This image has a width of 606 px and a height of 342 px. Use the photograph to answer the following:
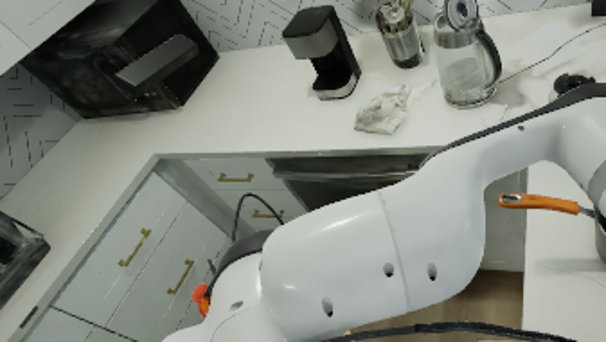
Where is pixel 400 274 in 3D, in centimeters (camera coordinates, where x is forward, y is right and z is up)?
(28.8, 7.7, -7.9)

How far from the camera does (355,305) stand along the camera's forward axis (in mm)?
298

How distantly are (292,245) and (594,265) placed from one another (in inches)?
26.65

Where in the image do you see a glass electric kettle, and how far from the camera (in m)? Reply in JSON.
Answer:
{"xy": [461, 17], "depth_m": 0.936}

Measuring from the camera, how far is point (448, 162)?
1.134ft

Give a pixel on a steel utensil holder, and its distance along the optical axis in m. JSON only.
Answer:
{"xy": [407, 40], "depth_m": 1.275}

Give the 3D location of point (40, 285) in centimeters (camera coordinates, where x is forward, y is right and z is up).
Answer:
(144.4, -72.3, -35.3)

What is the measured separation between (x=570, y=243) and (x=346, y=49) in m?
0.938

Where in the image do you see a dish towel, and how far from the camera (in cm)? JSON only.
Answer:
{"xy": [362, 117], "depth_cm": 122.3}

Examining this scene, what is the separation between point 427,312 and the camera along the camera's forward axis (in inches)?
65.66

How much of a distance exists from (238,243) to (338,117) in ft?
3.128

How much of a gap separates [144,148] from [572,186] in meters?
1.512

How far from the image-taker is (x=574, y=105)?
0.364 m

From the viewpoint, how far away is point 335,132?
1298mm

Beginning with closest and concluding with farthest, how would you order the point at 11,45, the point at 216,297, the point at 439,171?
the point at 439,171
the point at 216,297
the point at 11,45

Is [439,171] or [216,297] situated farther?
[216,297]

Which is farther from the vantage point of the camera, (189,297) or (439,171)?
(189,297)

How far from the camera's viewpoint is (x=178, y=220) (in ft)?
5.887

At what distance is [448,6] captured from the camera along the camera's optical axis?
36.37 inches

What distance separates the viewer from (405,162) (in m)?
1.205
